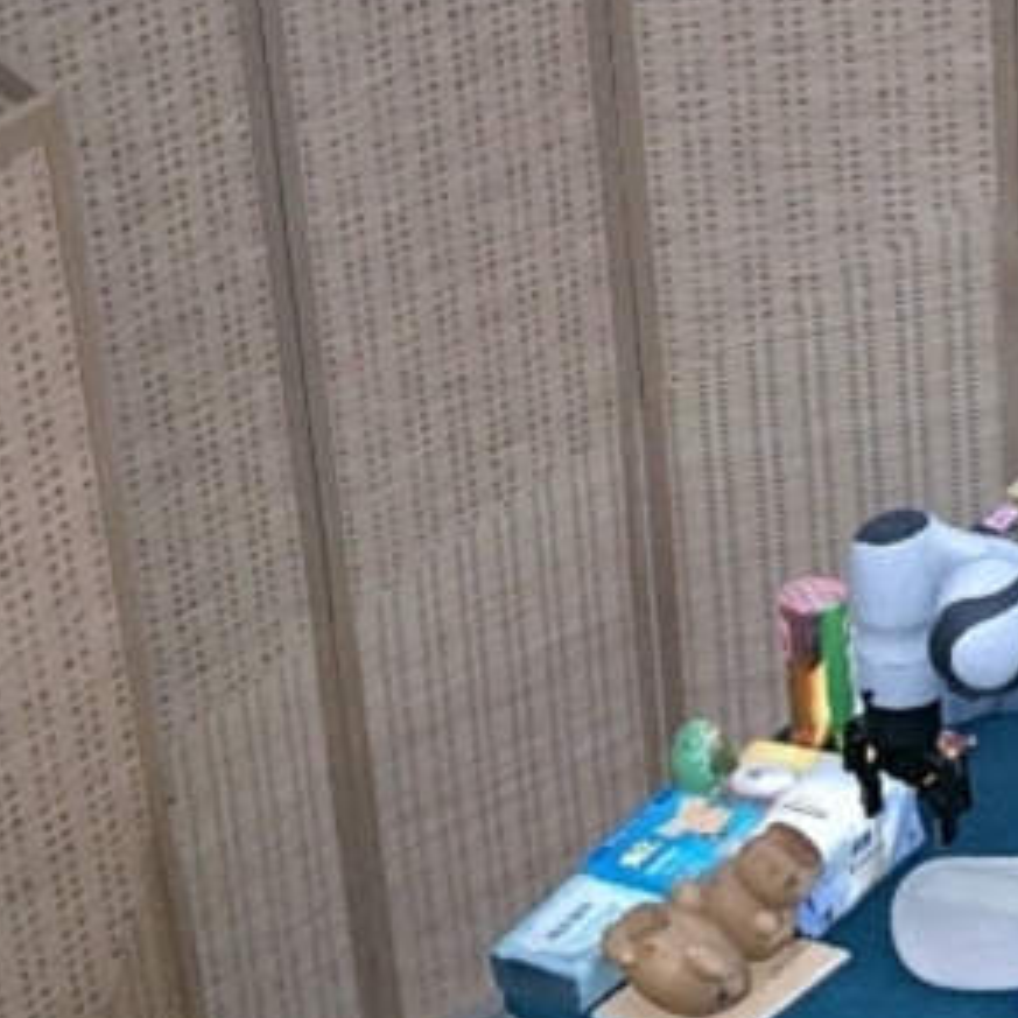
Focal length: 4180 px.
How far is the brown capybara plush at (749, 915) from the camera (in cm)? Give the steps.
True size ≈ 21.2 cm
Endpoints: (633, 987), (814, 875)
Apparent size = √((814 − 633)² + (987 − 875)²) = 213 px
Depth = focal length × true size ÷ apparent size = 4180 × 21.2 ÷ 213 = 416.0 cm
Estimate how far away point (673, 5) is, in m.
5.002
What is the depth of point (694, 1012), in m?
4.062
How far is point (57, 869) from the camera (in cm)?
400.2
